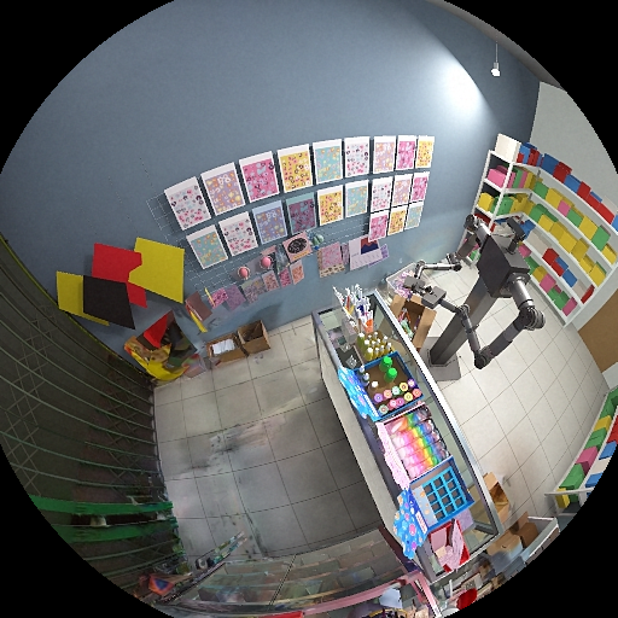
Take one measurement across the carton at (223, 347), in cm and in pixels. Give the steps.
Physical span ≈ 27.2 cm
Edge pixels: (220, 338), (230, 363)
Apparent span = √((230 - 220)² + (363 - 338)²) = 27 px
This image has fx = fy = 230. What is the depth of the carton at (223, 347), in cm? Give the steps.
Distance = focal length · physical span / apparent span = 230 · 27.2 / 27 = 231.7 cm
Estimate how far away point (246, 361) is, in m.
2.254
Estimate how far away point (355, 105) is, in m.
1.052
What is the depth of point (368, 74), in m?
0.883
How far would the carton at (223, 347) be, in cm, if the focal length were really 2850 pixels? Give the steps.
Distance = focal length · physical span / apparent span = 2850 · 27.2 / 27 = 2871.1 cm
